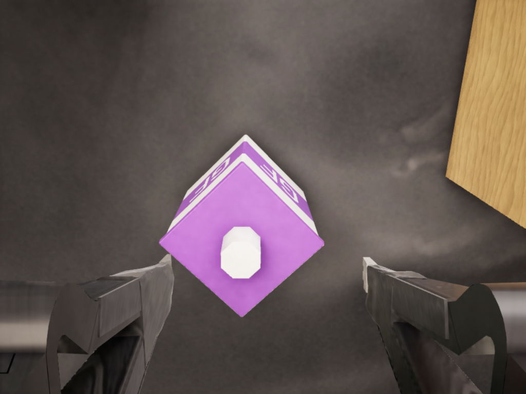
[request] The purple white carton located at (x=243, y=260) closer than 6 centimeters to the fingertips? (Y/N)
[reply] Y
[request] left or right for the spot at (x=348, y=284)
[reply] right
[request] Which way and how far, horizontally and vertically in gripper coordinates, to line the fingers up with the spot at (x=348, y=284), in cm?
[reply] right 5.3 centimeters, then down 6.1 centimeters
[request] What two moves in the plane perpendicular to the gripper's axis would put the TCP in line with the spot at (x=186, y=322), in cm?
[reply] left 5.2 centimeters, then down 8.7 centimeters
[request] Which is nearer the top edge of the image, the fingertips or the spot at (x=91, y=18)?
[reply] the spot at (x=91, y=18)
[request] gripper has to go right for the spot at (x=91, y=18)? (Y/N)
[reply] N
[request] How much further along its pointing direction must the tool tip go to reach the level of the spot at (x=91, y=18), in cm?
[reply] about 14.0 centimeters
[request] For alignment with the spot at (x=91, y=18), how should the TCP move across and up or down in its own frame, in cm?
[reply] left 9.5 centimeters, then up 9.9 centimeters
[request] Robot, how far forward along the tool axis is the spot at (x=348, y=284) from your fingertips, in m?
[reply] about 0.154 meters
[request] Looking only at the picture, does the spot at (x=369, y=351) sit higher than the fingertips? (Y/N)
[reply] N
